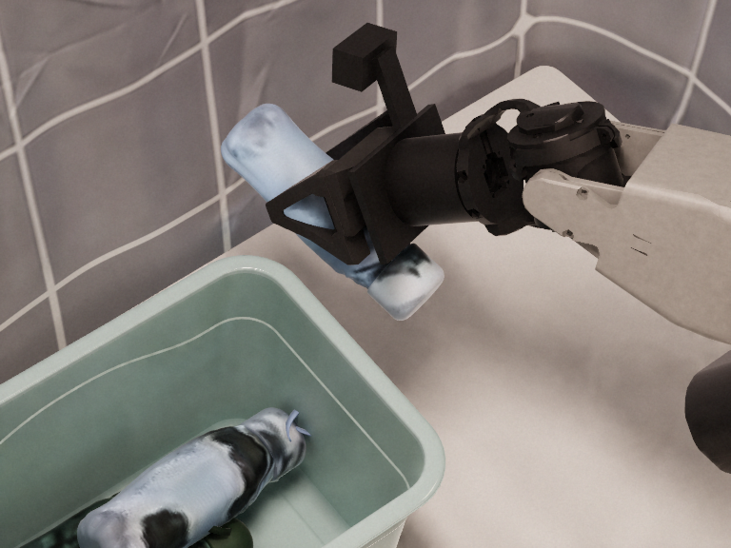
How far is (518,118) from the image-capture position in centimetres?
122.8

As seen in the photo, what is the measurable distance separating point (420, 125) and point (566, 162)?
14.7cm

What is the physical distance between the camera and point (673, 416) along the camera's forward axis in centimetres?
149.4

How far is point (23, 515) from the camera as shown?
4.469 feet

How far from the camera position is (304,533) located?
1413 mm

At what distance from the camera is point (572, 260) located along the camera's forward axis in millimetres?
1571

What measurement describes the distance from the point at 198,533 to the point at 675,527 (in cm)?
34.5

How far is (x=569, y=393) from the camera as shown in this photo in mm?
1500

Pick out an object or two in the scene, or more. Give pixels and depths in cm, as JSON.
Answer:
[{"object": "light blue folded umbrella", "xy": [277, 148], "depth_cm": 133.5}]

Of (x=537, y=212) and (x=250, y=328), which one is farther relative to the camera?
(x=250, y=328)

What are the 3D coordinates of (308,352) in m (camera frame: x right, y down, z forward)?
(-0.037, 0.052, 1.337)

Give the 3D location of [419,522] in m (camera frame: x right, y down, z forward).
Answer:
(0.038, 0.176, 1.429)

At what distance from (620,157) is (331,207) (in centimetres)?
18.5

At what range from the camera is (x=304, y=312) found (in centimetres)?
131.5

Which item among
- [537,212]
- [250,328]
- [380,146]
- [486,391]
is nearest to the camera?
[537,212]

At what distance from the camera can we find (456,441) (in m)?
1.47

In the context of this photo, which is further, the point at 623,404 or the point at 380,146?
the point at 623,404

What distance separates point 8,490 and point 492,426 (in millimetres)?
362
